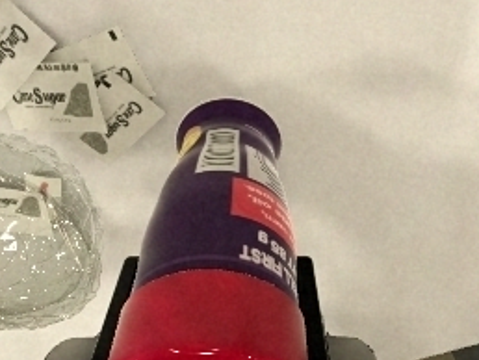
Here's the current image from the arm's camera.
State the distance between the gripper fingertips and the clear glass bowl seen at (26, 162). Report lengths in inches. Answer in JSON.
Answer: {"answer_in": 4.8}
